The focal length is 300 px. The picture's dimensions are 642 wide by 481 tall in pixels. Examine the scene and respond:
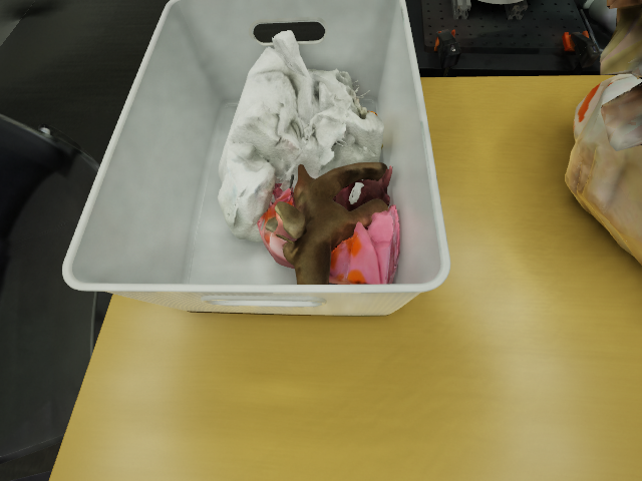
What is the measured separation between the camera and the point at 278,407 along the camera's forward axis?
0.321 m

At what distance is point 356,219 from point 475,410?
0.234 meters

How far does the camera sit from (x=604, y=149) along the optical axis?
0.973 ft

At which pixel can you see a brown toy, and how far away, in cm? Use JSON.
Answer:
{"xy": [312, 214], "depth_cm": 33.2}

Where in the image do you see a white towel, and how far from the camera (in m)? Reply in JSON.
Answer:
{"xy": [278, 125], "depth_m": 0.362}

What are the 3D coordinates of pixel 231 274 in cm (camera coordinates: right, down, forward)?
(-11.4, 4.3, 38.0)

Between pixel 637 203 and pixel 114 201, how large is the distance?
506 mm

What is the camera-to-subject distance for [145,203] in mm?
317

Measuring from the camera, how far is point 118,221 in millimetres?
278

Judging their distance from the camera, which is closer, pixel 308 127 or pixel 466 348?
pixel 466 348

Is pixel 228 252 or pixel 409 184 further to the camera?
pixel 228 252

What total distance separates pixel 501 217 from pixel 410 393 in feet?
0.835

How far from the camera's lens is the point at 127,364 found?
347mm

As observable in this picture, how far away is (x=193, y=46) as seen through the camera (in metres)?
0.416

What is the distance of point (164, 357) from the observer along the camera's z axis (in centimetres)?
34.8

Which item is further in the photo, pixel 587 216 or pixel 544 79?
pixel 544 79

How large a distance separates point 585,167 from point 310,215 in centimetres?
31.2

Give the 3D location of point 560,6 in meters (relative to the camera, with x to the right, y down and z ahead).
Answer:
(0.482, -0.472, 0.605)

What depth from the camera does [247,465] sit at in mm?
301
